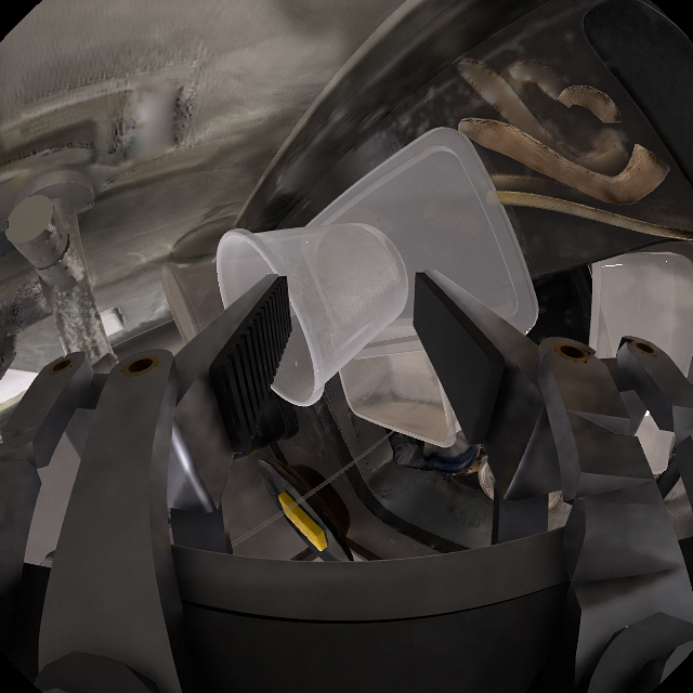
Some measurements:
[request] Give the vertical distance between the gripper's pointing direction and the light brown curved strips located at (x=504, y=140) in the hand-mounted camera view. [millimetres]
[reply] Roughly 69mm up.
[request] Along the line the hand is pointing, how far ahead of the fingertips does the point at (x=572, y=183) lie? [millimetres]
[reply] It's 12mm.
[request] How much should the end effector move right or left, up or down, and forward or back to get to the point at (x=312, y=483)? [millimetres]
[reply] It's 55mm to the left, 371mm down and 220mm forward.
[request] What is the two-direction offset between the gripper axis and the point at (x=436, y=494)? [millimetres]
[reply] Aligning the claw with the point at (x=436, y=494) in gripper coordinates takes 133mm to the right and 350mm down.
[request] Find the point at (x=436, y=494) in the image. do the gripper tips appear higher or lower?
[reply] The gripper tips are higher in the image.
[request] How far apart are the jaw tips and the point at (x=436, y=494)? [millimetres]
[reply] Estimated at 414mm.
